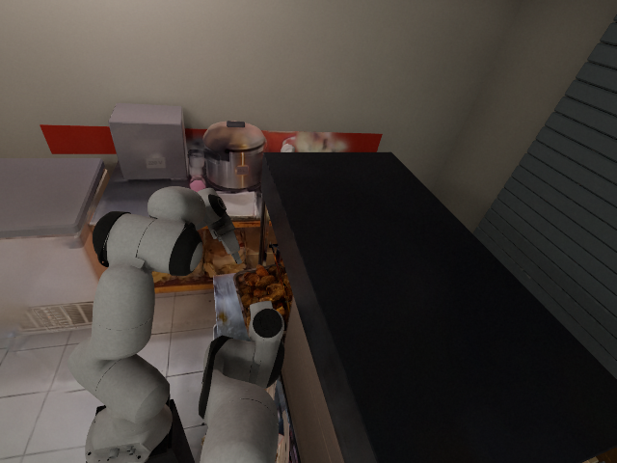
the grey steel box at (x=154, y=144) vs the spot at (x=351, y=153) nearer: the spot at (x=351, y=153)
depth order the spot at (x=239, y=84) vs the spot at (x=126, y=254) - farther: the spot at (x=239, y=84)
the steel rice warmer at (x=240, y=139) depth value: 1.83 m
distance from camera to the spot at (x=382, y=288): 0.60 m
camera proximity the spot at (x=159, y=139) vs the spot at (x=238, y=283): the spot at (x=238, y=283)
